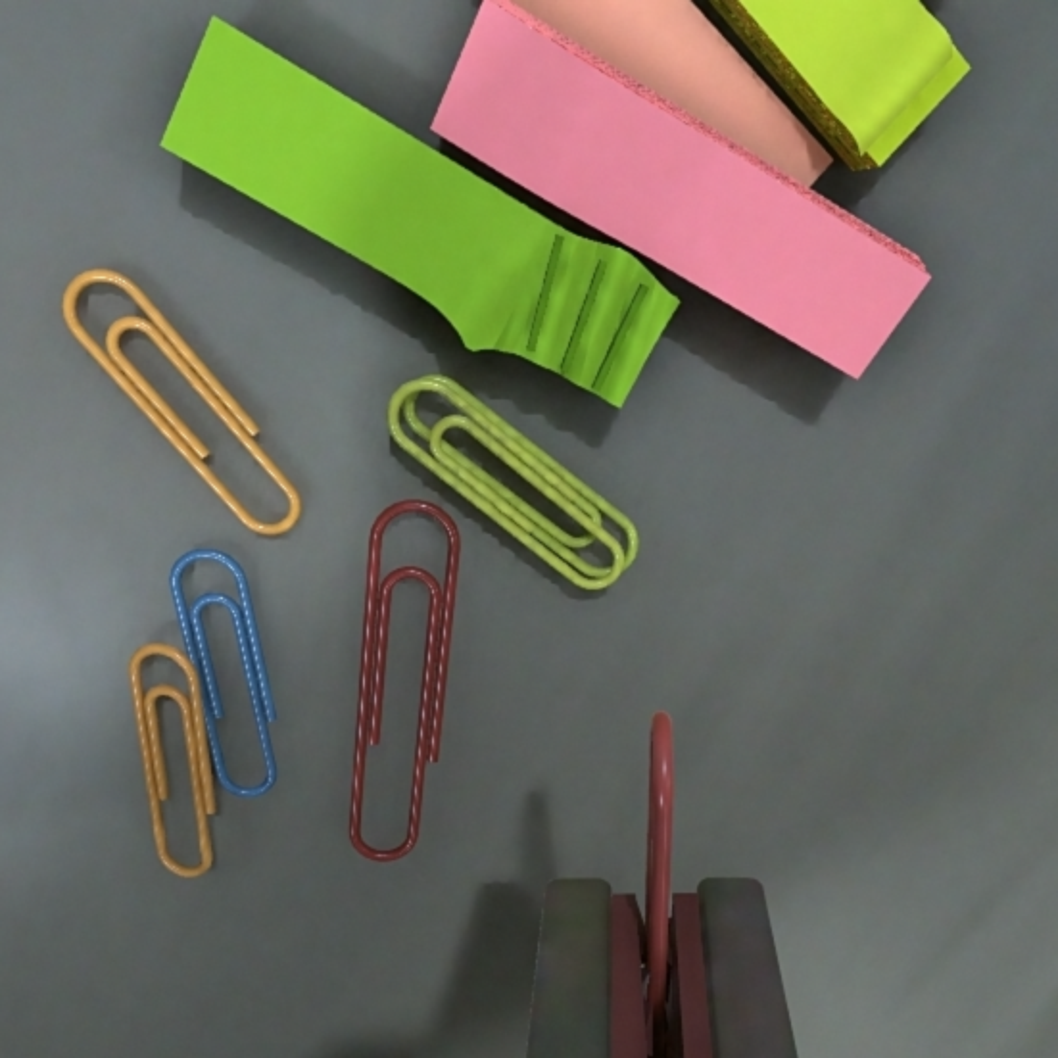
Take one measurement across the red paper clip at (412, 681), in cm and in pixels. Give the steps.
Real size ≈ 1.0 cm
Opposite edges: (359, 677), (445, 684)
Apparent size = √((445 − 359)² + (684 − 677)²) = 86 px
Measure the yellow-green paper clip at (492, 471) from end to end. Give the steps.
Real size ≈ 3.3 cm
Opposite edges: (395, 392), (619, 575)
Apparent size = √((619 − 395)² + (575 − 392)²) = 289 px
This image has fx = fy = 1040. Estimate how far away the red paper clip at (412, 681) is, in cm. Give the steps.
Depth = focal length × real size ÷ apparent size = 1040 × 1.0 ÷ 86 = 12.1 cm
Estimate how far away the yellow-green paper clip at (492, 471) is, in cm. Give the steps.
Depth = focal length × real size ÷ apparent size = 1040 × 3.3 ÷ 289 = 11.9 cm
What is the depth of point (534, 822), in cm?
13.9
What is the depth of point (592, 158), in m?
0.099
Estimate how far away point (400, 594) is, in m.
0.125
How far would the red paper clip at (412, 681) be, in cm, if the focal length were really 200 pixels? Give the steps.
Depth = focal length × real size ÷ apparent size = 200 × 1.0 ÷ 86 = 2.3 cm
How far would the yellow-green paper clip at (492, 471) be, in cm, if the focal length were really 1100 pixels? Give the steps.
Depth = focal length × real size ÷ apparent size = 1100 × 3.3 ÷ 289 = 12.6 cm
